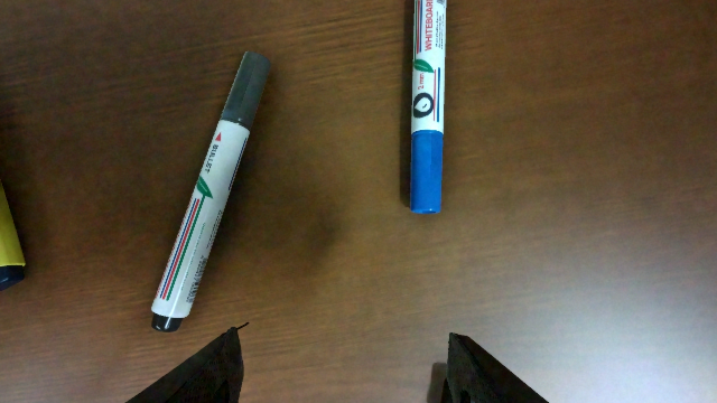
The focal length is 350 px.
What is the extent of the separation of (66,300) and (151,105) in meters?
0.11

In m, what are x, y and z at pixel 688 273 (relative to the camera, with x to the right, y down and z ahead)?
(0.154, 0.034, 0.162)

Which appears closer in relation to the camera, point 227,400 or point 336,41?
point 227,400

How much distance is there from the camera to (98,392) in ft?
0.54

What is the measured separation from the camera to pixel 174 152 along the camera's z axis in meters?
0.18

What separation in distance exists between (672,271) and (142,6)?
30.6cm

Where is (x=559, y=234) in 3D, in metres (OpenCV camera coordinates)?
(0.097, 0.016, 0.167)

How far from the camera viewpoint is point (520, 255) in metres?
0.17

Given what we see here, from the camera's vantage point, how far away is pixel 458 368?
8.6 cm

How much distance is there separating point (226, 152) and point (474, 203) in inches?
4.81

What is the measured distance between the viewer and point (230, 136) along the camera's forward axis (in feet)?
0.54

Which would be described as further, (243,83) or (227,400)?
(243,83)

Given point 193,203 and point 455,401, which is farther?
point 193,203

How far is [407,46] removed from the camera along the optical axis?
0.18 m

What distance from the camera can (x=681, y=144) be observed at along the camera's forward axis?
0.561 ft

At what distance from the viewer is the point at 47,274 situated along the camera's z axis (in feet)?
0.57

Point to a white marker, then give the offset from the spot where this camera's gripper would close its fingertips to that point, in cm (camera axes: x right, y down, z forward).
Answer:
[429, 88], offset (3.7, -9.5, 7.0)

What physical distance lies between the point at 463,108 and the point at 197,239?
14.5cm
